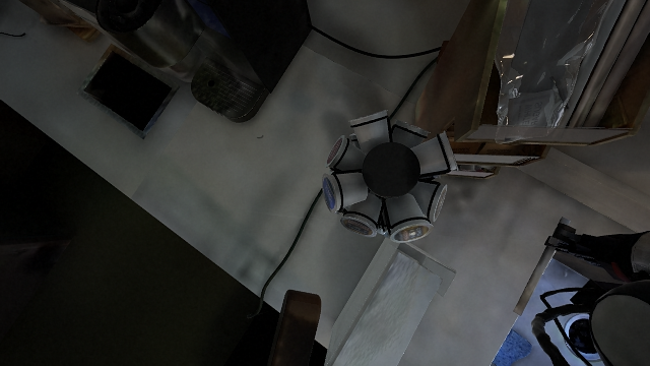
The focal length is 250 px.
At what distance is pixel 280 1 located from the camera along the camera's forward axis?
53.2 cm

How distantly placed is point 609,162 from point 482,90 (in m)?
0.36

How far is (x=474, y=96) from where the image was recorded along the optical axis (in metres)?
0.29

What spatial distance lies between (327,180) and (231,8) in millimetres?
368

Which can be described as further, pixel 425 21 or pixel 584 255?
pixel 425 21

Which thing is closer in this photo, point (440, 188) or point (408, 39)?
point (440, 188)

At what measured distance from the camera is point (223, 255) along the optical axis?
64.0 centimetres

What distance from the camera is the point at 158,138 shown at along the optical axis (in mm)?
708

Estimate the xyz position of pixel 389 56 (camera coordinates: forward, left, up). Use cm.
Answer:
(65.1, -16.9, 33.1)

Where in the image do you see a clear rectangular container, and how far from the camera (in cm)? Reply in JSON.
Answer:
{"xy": [446, 283], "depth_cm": 42.0}

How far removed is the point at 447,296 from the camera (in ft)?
1.86

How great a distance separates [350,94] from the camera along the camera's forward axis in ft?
2.16

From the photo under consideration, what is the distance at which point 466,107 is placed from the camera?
12.41 inches

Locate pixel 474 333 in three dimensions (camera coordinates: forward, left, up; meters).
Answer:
(0.551, -0.332, -0.334)

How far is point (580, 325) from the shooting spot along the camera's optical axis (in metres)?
0.71

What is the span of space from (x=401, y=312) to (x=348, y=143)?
29.0 cm

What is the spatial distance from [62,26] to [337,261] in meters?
1.14

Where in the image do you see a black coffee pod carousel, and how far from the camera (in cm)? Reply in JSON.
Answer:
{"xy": [391, 180], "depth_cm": 28.2}

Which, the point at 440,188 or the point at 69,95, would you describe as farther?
the point at 69,95
